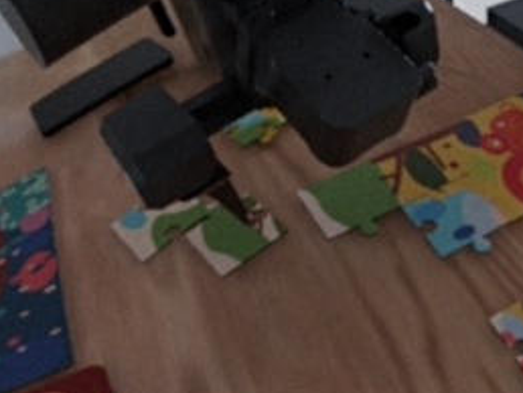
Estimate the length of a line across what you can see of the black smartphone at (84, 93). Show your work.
Real size ~ 16.8 cm
Edges: (36, 123), (164, 46)
Apparent size = sqrt((164 - 36)**2 + (123 - 46)**2) = 149 px
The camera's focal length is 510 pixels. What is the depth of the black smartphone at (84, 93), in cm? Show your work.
Distance from the camera = focal length * real size / apparent size = 510 * 16.8 / 149 = 57.5 cm
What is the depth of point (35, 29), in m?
0.148
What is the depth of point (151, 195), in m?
0.228
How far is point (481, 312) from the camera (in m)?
0.271
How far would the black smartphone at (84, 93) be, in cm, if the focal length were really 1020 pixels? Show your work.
Distance from the camera = focal length * real size / apparent size = 1020 * 16.8 / 149 = 115.0 cm
